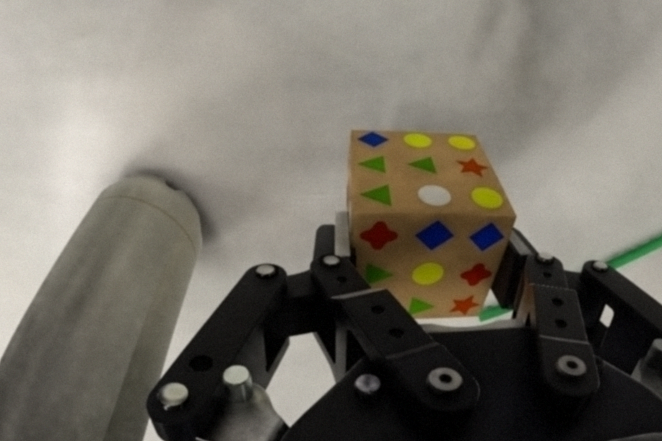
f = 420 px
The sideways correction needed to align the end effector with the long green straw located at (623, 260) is 17.9cm right.
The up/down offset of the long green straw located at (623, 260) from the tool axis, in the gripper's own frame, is 6.1cm down.
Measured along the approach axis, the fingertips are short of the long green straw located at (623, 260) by 6.7cm.
